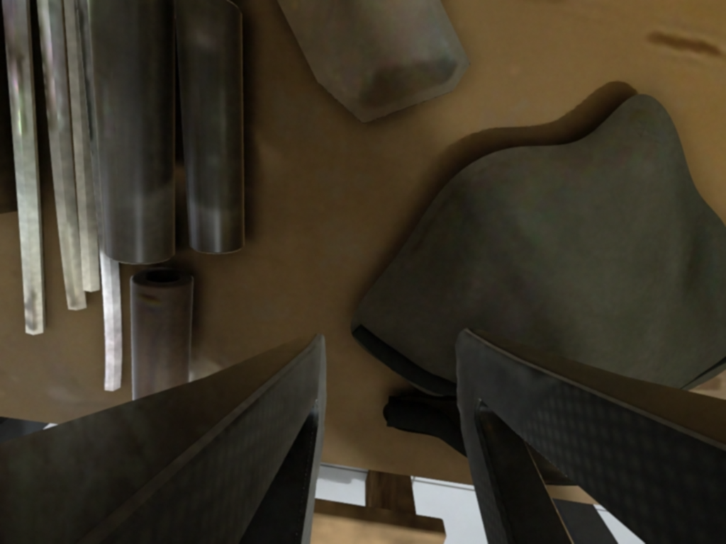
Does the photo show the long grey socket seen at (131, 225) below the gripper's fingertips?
no
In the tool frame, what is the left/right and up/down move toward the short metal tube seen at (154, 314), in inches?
3.0 in to the left, 0.5 in down
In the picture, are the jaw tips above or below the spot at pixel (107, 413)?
above
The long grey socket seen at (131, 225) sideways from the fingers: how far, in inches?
3.0 in to the left
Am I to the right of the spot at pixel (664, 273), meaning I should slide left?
no
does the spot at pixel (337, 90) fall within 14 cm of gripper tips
yes
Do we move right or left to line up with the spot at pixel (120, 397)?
left
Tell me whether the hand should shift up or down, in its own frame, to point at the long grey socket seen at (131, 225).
up
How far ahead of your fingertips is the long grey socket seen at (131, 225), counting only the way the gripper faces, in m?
approx. 0.042 m
